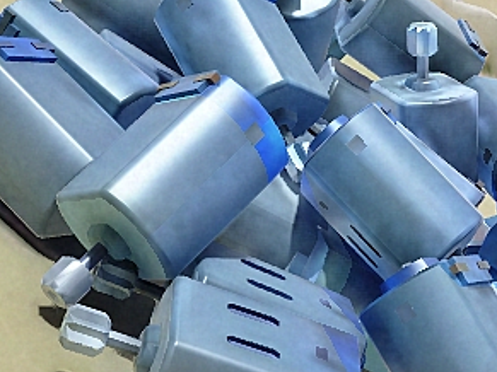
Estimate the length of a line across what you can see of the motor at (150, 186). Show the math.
Real size: about 3.0 cm
Endpoints: (56, 204), (288, 162)
Size in the image = sqrt((288 - 56)^2 + (204 - 162)^2) = 236 px
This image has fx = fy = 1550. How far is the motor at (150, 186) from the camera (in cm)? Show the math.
Depth = focal length * real size / size in the image = 1550 * 3.0 / 236 = 19.7 cm
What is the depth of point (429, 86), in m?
0.263
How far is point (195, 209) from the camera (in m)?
0.191
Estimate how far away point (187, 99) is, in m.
0.197
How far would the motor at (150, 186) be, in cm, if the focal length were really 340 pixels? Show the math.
Depth = focal length * real size / size in the image = 340 * 3.0 / 236 = 4.3 cm
